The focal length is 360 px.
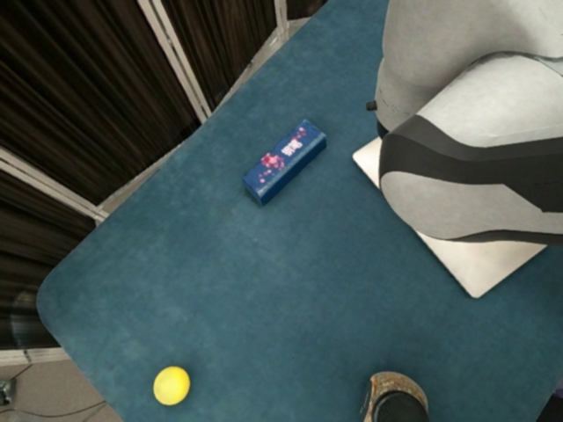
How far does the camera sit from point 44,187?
43.65 inches

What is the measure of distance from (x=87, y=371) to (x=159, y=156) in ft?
3.235

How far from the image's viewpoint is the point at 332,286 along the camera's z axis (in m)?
0.575

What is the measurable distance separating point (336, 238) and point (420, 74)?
0.353m

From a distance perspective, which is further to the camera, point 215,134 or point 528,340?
point 215,134

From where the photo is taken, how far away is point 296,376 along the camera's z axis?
537mm

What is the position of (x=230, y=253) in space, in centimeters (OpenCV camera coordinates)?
(-8.7, 7.2, 60.6)

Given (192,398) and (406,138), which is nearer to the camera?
(406,138)

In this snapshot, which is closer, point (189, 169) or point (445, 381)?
point (445, 381)

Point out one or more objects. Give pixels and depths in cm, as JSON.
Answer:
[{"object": "blue long box", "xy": [281, 171], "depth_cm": 60.8}, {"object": "yellow ball", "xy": [176, 381], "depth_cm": 50.7}]

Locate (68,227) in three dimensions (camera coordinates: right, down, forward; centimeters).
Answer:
(-69.7, 5.3, 117.2)

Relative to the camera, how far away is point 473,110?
22.2 centimetres

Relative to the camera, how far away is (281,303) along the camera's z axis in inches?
22.55

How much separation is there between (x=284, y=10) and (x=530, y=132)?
1.577 meters

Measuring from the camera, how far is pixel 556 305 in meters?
0.539

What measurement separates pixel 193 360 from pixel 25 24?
0.803 m

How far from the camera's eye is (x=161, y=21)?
39.12 inches

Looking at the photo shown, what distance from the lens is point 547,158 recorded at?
155 millimetres
